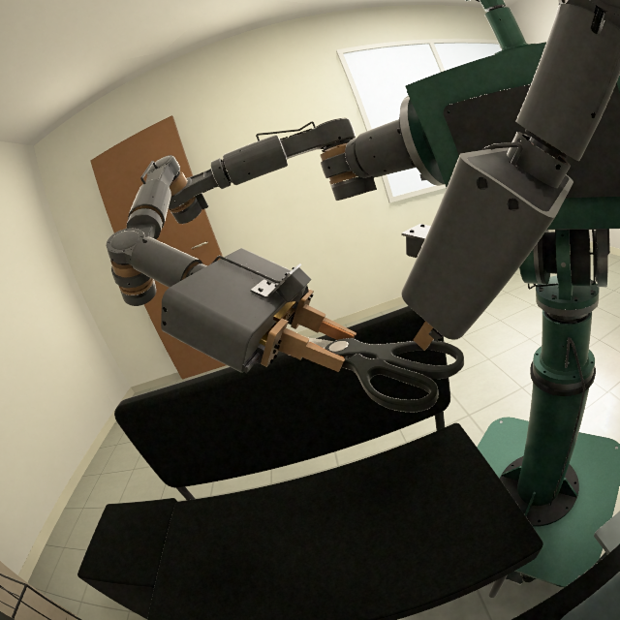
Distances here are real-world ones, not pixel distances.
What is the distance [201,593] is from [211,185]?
3.010 ft

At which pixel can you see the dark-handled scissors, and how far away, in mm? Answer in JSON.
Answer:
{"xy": [407, 373], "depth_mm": 231}

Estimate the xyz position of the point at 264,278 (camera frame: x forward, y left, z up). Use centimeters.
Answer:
(31.9, 4.6, 3.2)

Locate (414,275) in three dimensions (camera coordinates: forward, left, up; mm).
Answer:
(160, -55, 18)

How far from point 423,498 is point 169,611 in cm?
66.6

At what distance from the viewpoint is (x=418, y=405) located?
198 millimetres

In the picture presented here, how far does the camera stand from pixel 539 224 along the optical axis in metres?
0.097

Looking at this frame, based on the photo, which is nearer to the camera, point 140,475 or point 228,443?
point 228,443

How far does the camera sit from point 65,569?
0.877 meters

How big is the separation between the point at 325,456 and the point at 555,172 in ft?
4.784

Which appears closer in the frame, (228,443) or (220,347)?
(220,347)

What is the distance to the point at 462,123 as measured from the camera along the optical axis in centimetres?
33.0

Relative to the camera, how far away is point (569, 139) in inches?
4.00

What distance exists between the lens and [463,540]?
46.9cm

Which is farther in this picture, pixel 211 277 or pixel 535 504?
pixel 535 504

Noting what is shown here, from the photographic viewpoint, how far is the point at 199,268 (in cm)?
30.8

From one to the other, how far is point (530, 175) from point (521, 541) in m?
0.664

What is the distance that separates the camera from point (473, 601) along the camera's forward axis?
55.2 centimetres
